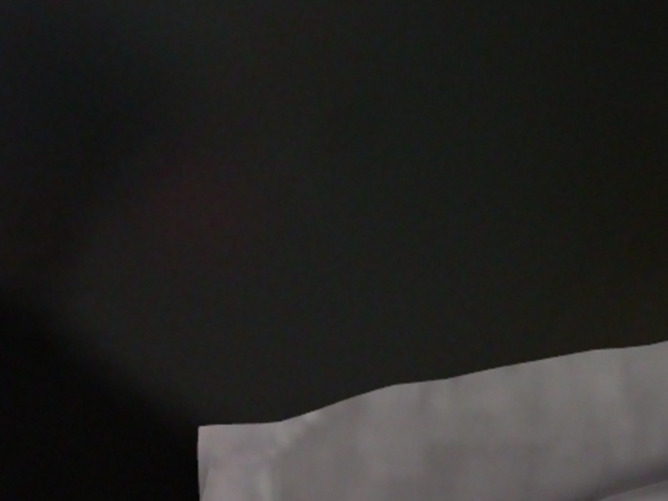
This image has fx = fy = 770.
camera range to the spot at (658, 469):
150mm.
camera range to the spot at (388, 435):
119mm.
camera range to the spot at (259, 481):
97mm.
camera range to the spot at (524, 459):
132mm.
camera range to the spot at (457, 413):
122mm.
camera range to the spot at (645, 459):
145mm.
